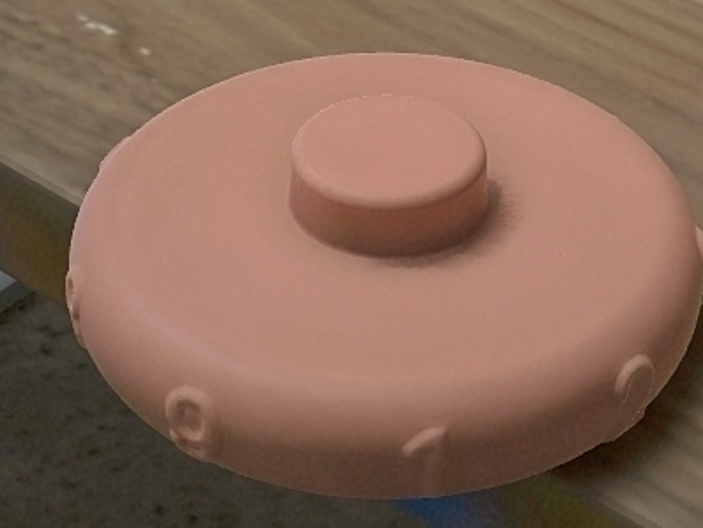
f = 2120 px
The spot at pixel column 6, row 206 further away than the spot at pixel column 245, row 505? Answer: no
Calculate the distance from the spot at pixel column 386, row 87 to the spot at pixel column 618, row 236. Answer: approximately 4.6cm
Let me know the depth of the spot at pixel column 618, row 236. Answer: approximately 27.7cm
